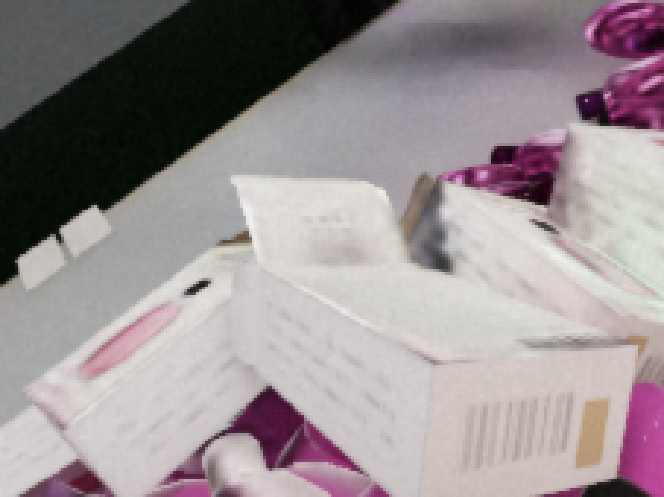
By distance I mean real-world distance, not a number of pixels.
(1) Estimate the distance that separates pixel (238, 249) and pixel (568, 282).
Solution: 4 inches
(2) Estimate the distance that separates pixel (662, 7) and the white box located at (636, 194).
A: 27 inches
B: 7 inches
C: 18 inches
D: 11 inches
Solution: D: 11 inches
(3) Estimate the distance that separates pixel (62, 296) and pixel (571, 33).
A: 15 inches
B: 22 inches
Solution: A: 15 inches
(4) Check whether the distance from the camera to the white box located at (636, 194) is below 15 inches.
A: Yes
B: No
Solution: A: Yes
